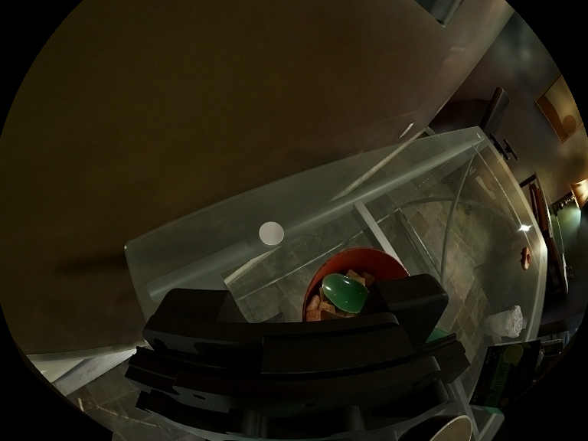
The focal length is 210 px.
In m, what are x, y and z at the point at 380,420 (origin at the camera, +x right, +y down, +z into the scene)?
(0.018, 0.042, 0.027)

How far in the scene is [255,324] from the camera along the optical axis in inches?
1.54

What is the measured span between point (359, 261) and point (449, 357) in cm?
17.1

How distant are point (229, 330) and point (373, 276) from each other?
194 mm

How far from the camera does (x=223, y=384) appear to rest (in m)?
0.03

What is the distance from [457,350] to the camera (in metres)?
0.03

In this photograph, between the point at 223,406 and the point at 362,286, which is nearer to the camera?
the point at 223,406

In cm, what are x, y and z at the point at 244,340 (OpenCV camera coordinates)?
(-1.0, 2.3, 3.5)

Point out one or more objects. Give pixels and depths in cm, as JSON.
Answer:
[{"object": "green spoon", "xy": [350, 286], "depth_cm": 19.4}]

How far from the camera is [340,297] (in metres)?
0.19

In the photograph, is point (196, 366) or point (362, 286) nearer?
point (196, 366)

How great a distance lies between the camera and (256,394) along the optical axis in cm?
2.5

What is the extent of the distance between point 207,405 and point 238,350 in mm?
15

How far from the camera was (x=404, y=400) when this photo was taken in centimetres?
3.0

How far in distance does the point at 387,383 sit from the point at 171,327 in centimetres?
4.4

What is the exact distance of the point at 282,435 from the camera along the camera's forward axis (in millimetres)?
27

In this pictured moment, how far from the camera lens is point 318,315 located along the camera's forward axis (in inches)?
6.84
